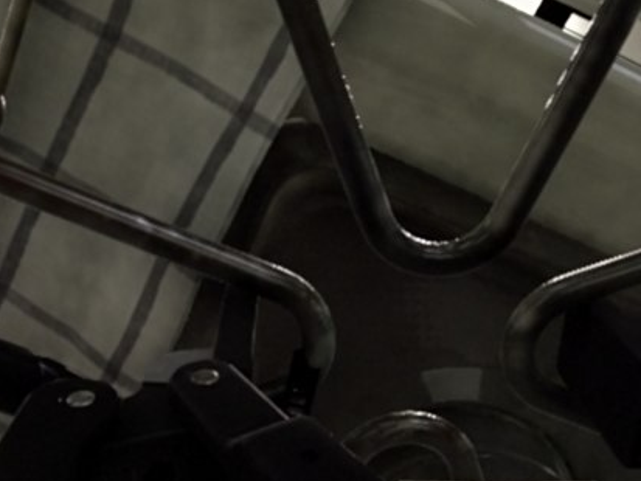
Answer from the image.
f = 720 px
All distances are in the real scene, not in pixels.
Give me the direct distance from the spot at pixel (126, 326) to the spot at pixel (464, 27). about 11.8 centimeters
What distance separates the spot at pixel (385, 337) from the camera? about 24.3 centimeters
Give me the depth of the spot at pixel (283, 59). about 17.6 centimeters
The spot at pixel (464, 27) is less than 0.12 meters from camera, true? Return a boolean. false
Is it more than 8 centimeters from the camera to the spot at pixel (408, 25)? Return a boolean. true
